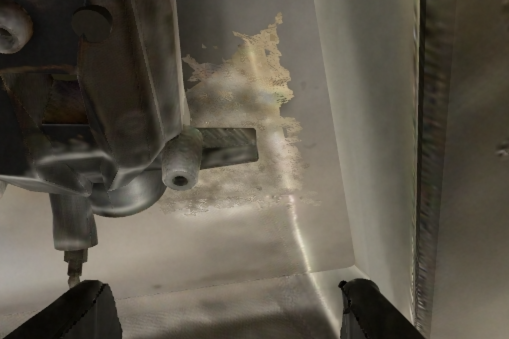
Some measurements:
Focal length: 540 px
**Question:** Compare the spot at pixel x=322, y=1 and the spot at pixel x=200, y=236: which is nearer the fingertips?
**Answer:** The spot at pixel x=322, y=1.

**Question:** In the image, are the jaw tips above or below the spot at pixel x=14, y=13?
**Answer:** Below.

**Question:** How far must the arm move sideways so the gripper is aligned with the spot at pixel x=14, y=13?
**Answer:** Left: 69 mm.

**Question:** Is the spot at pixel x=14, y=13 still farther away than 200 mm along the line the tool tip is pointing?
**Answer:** Nope.

